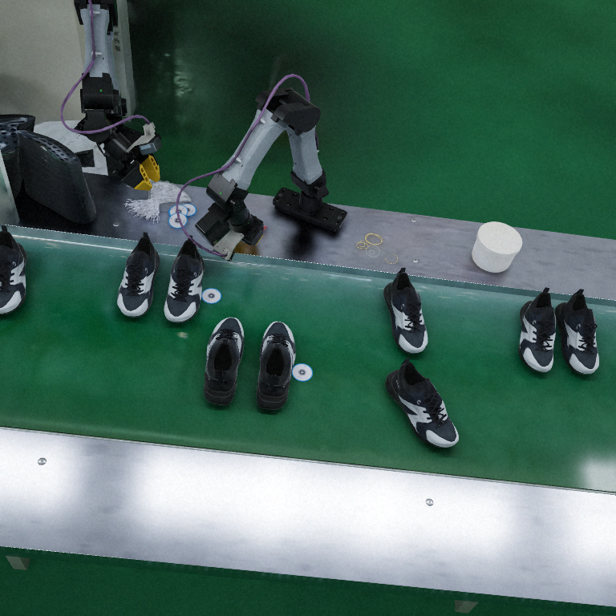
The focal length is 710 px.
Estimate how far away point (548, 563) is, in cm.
141.7
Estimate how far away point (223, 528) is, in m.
1.385
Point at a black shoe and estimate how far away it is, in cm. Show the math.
Pixel: (427, 426)
Endpoints: (398, 369), (448, 446)
Size in the image = sqrt((448 - 398)^2 + (446 - 369)^2) = 92 px
Physical size: about 20.0 cm
Depth = focal length * physical size / size in the image = 710 * 20.0 / 92 = 154.3 cm
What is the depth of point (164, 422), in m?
1.542
